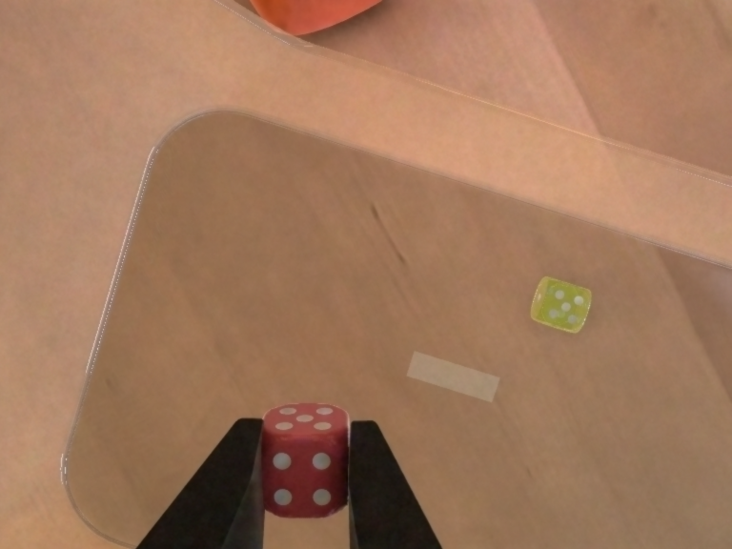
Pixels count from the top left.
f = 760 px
Q1. distance camera the point at (x=442, y=43)
A: 374 millimetres
B: 152 millimetres
C: 97 millimetres
D: 238 millimetres
A1. D

Q2. What is the distance between the camera and the small yellow-green die located at (x=573, y=300)?
A: 81 millimetres
B: 49 millimetres
C: 227 millimetres
D: 136 millimetres
A2. C

Q3. Work out how far the small red die located at (x=308, y=479) is from the camera's viewpoint.
A: 116 millimetres
B: 177 millimetres
C: 272 millimetres
A3. A

Q4. The small red die located at (x=308, y=479) is how far from the point at (x=300, y=498)?
A4. 3 millimetres

